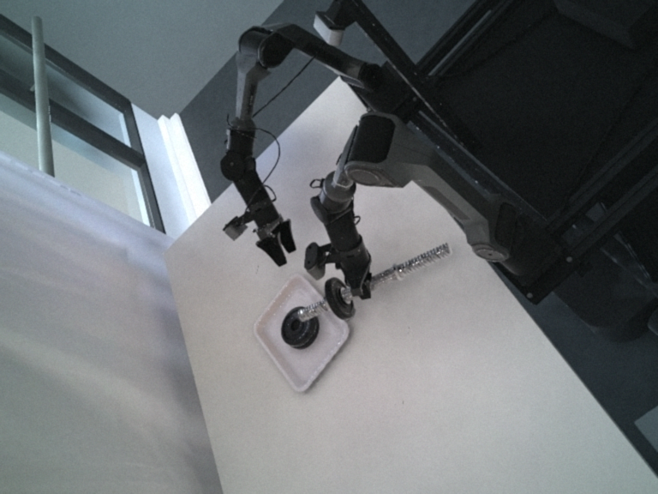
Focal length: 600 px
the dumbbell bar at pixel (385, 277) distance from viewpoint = 1.21 metres
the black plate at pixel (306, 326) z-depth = 1.38 metres
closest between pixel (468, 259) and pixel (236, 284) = pixel (468, 259)
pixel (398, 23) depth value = 2.86 metres
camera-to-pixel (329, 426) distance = 1.27 metres
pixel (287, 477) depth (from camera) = 1.29 metres
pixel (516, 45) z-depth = 1.39 metres
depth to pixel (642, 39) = 1.18 metres
